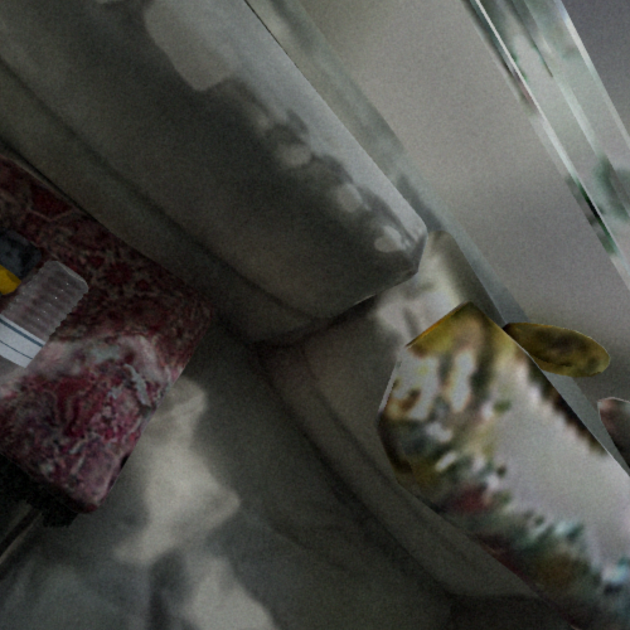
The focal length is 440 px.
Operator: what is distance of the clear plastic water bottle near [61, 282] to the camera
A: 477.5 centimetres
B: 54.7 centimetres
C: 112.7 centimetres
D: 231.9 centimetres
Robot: B
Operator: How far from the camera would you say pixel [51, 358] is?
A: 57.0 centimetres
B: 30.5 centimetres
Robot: A
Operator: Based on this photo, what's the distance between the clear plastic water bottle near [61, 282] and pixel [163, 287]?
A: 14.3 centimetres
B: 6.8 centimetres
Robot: A
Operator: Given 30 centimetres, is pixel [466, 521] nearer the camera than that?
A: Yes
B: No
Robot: B
